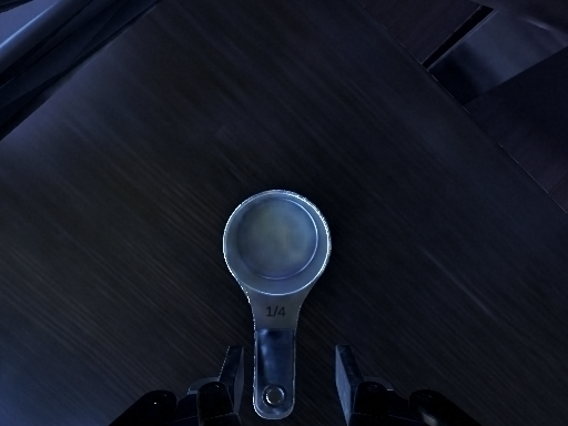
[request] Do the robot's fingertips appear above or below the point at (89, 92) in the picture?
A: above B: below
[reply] B
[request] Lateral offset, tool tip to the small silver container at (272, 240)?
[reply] left 1.0 centimeters
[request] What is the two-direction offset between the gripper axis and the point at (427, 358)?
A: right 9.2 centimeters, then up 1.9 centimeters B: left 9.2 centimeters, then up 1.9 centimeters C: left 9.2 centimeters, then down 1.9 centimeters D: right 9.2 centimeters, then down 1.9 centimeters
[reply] D
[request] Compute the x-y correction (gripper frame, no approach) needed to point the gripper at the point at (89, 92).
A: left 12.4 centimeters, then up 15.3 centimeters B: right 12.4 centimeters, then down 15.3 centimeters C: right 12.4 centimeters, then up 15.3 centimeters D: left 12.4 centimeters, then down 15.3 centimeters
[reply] A
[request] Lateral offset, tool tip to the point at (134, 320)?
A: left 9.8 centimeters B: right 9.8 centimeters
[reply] A
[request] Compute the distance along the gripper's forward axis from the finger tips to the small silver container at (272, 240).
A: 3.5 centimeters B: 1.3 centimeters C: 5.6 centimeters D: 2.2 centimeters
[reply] A
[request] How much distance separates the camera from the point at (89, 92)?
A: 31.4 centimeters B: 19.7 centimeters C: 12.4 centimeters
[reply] B
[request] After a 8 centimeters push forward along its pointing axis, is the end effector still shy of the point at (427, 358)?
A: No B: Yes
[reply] A
